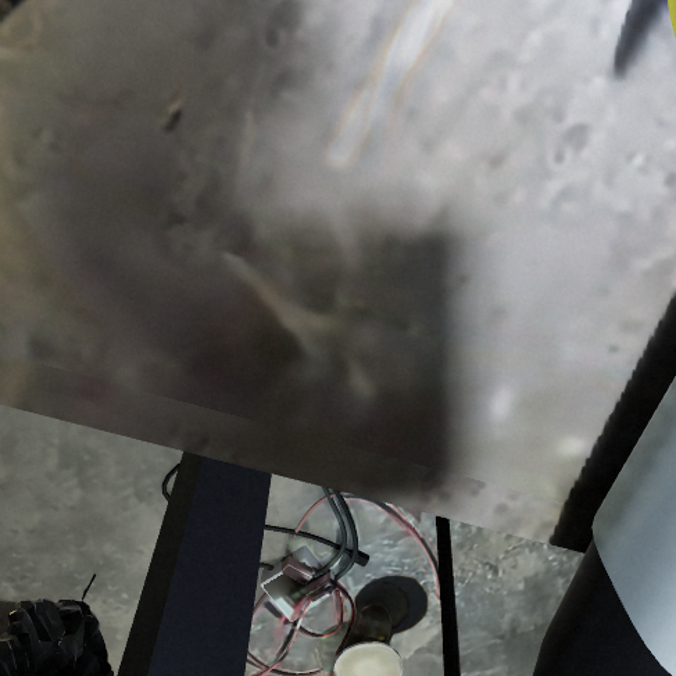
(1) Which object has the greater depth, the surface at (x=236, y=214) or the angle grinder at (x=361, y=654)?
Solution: The angle grinder at (x=361, y=654) is further away.
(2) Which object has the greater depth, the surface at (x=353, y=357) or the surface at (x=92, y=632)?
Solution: The surface at (x=353, y=357) is further away.
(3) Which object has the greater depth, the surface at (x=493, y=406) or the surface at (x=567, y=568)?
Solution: The surface at (x=567, y=568) is further away.
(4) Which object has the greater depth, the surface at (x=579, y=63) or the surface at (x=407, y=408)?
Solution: The surface at (x=407, y=408) is further away.
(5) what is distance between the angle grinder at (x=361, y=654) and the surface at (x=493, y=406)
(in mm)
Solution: Straight line: 1201mm.
